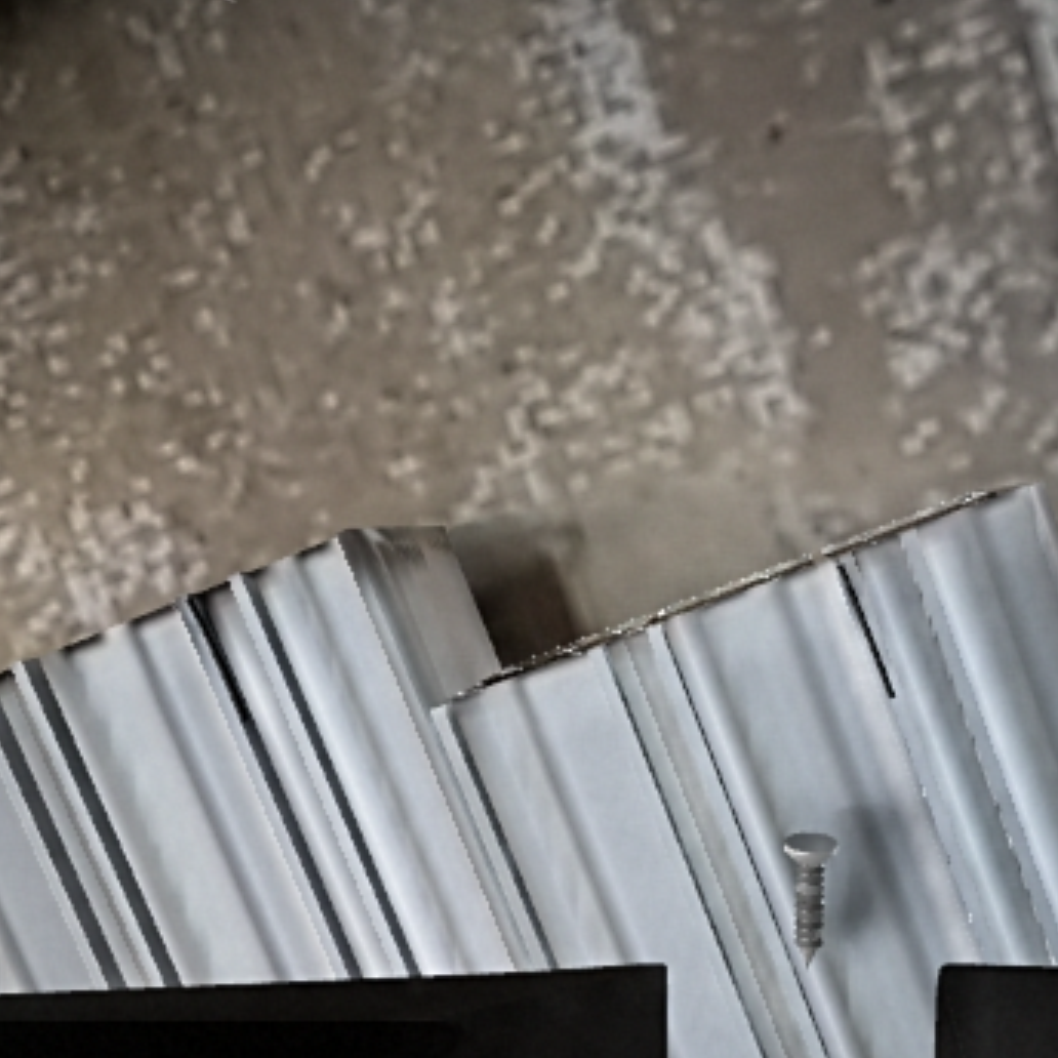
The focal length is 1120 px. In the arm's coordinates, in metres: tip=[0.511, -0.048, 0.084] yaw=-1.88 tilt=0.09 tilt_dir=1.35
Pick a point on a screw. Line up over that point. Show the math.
Screw: pixel (810, 878)
Spot straight below the gripper: (792, 819)
Offset right in the image ≈ 0.003 m
Offset up in the image ≈ -0.006 m
Image right, in the arm's axes = (cos(yaw), sin(yaw)) = (cos(-1.88), sin(-1.88)) = (-0.304, -0.953)
Image up, in the arm's axes = (-sin(yaw), cos(yaw)) = (0.953, -0.304)
Move = offset right · image right + offset up · image up = 0.003 · (-0.304, -0.953) + (-0.006) · (0.953, -0.304) = (-0.007, -0.001) m
New position = tip + move = (0.511, -0.048) + (-0.007, -0.001) = (0.504, -0.049) m
Distance to move = √((-0.007)² + (-0.001)²) = 0.007 m
Already lined up (within 0.02 m)? 0.007 < 0.02, so yes
